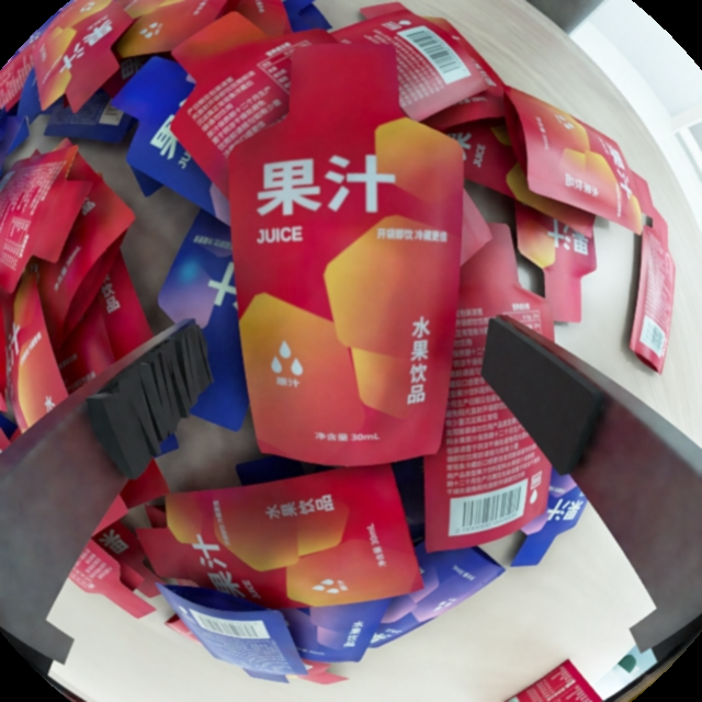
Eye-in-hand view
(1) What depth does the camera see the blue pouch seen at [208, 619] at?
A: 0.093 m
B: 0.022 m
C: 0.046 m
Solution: A
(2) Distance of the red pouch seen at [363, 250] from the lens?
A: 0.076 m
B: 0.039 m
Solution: A
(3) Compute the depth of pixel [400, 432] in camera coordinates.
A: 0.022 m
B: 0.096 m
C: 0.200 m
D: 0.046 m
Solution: B
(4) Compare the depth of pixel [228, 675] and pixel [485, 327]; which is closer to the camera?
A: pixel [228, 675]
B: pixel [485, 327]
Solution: B
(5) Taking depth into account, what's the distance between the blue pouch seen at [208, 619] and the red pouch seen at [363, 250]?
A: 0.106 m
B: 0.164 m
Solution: B
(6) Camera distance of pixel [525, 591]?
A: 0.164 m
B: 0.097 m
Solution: A
